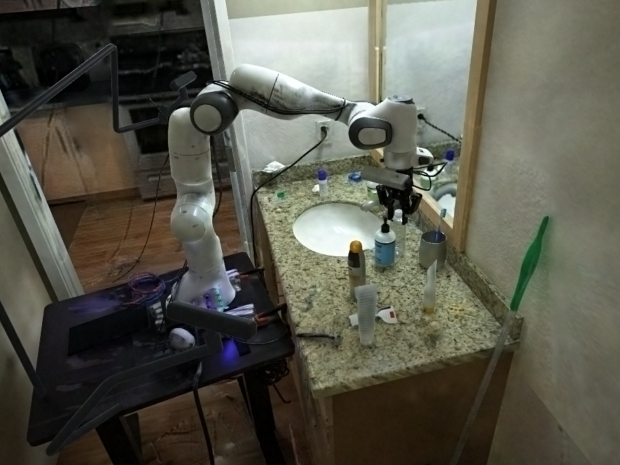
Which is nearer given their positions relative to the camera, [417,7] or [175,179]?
[175,179]

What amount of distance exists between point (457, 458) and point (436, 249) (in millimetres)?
633

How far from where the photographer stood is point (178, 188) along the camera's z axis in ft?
4.523

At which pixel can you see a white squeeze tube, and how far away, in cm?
[426, 300], 132.3 cm

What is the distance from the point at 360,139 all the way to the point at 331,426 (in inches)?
30.12

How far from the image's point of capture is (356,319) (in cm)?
131.0

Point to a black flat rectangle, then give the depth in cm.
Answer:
[99, 327], 154.5 cm

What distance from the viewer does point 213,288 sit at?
58.03 inches

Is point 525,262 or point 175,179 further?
point 175,179

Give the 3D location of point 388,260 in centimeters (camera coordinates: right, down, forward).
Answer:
(25.7, 9.0, 152.7)

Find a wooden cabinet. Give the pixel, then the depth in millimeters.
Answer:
[317, 419], 1442 millimeters

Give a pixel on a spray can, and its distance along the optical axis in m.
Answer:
[357, 269], 1.365 m

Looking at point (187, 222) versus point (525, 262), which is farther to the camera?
point (187, 222)

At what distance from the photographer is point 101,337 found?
150.5 centimetres

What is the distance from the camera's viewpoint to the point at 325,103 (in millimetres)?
1272

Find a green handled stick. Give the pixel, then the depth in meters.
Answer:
(522,282), 1.100 meters

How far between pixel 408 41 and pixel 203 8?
2.846 feet

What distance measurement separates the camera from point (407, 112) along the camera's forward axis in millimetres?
1165

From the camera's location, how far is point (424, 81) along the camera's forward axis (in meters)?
1.531

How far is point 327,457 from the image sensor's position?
52.47 inches

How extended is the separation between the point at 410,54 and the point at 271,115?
0.676 metres

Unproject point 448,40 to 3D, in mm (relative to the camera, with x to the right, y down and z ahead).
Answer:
(398, -550, 1336)
